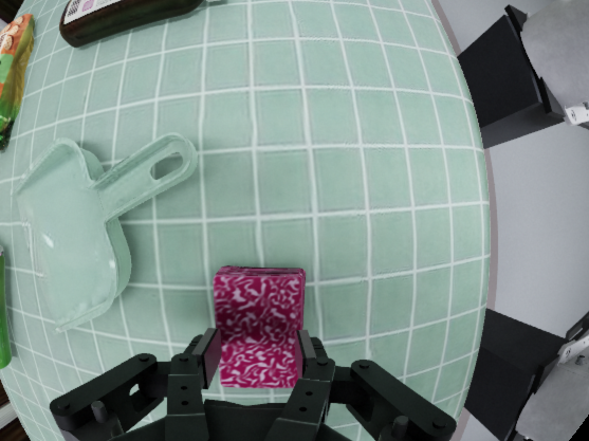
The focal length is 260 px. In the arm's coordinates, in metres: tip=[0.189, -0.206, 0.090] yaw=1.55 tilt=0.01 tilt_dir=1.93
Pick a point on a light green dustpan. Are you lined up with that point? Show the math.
Light green dustpan: pixel (61, 194)
Going straight down, the gripper lands at: (258, 334)
Error right in the image: about -0.174 m
Error up in the image: about 0.093 m
Image right, in the arm's axes = (cos(yaw), sin(yaw)) = (cos(1.55), sin(1.55)) = (0.021, 1.000)
Image up, in the arm's axes = (-sin(yaw), cos(yaw)) = (-1.000, 0.021)
Move = error right * image right + error up * image up = -0.174 * (0.021, 1.000) + 0.093 * (-1.000, 0.021) = (-0.097, -0.172) m
Target = tip + move = (0.189, -0.206) + (-0.097, -0.172) = (0.092, -0.378) m
Length of the move = sqrt((-0.097)^2 + (-0.172)^2) = 0.197 m
Lined up (within 0.02 m)? 0.197 >= 0.02, so no
